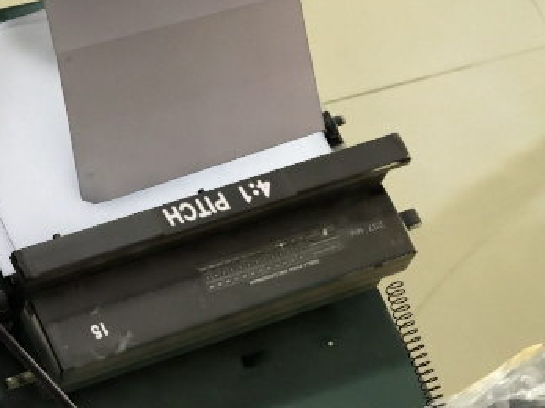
Question: What is the distance between the point at (528, 7) and the black binding machine at (124, 283), measured point to point?
[A] 450 cm
[B] 779 cm
[C] 260 cm
[D] 150 cm
Answer: [D] 150 cm

Question: If I'm looking through this camera, how far away is the black binding machine at (124, 283)?
[A] 226 cm
[B] 143 cm
Answer: [A] 226 cm

Question: Estimate the distance from the camera to the point at (528, 7).
[A] 643 cm
[B] 1137 cm
[C] 364 cm
Answer: [C] 364 cm

Question: does the point at (289, 380) sit closer to the lens than the point at (451, 328) does
[A] No
[B] Yes
Answer: [B] Yes

Question: I want to know how far the point at (5, 32) is from the camera.
[A] 145 cm
[B] 89 cm
[C] 236 cm
Answer: [C] 236 cm

